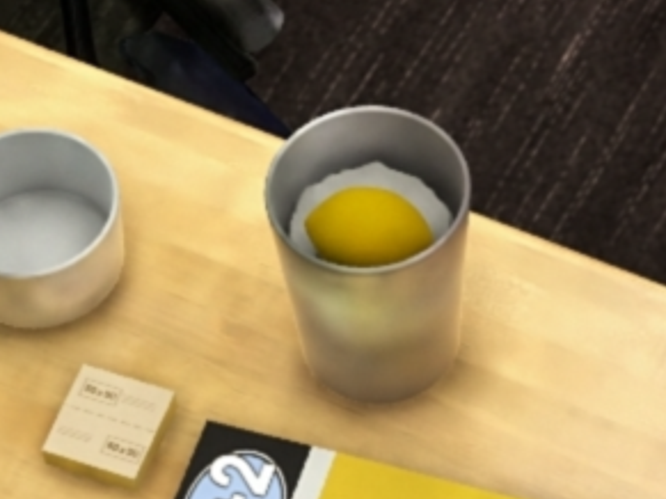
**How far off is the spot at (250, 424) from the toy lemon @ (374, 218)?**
0.5 ft.

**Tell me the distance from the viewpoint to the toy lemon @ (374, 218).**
4.3 ft.

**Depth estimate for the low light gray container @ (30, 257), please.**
4.9 ft.

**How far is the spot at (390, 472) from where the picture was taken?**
4.6 ft.

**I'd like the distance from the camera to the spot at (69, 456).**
4.6 ft.

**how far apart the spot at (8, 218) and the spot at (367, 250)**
0.8 ft.

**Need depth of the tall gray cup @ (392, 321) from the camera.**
4.5 ft.

